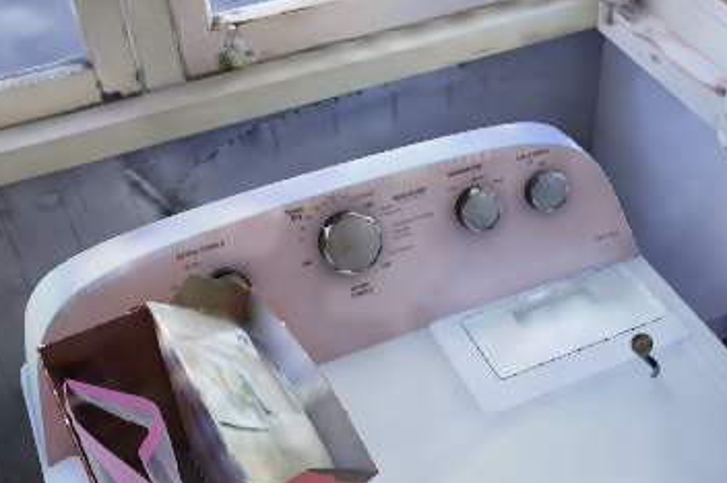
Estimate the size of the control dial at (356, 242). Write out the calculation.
Physical size ≈ 7.0 cm
Edges: (318, 242), (382, 242)
Apparent size = 382 - 318 = 64 px
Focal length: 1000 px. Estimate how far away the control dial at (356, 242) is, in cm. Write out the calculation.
Distance from the camera = focal length · physical size / apparent size = 1000 · 7.0 / 64 = 109.4 cm
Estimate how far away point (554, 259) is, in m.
1.21
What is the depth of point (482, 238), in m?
1.17
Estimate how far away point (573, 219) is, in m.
1.20
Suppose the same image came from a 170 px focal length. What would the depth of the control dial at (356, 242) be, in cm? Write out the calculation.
Distance from the camera = focal length · physical size / apparent size = 170 · 7.0 / 64 = 18.6 cm
